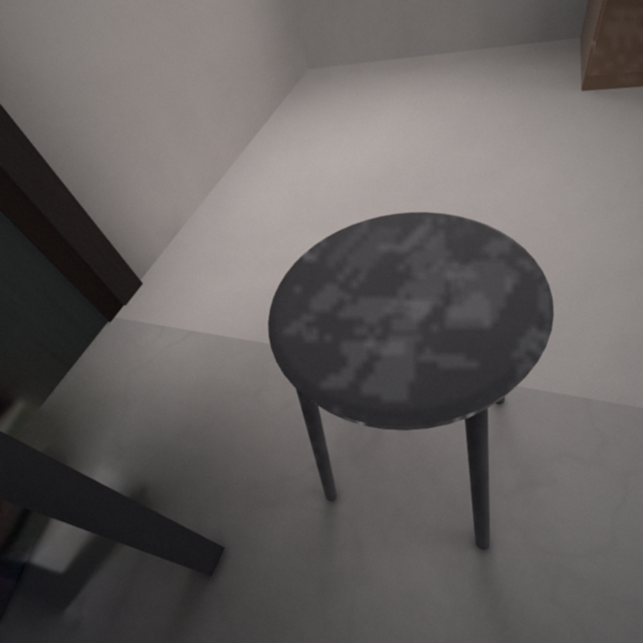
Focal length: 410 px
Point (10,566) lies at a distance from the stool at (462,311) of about 100.4 centimetres.
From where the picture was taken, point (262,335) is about 112.0 centimetres away.
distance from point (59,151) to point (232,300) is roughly 60.0 centimetres
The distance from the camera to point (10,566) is 82.9 centimetres.
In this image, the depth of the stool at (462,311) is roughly 44.9 centimetres.
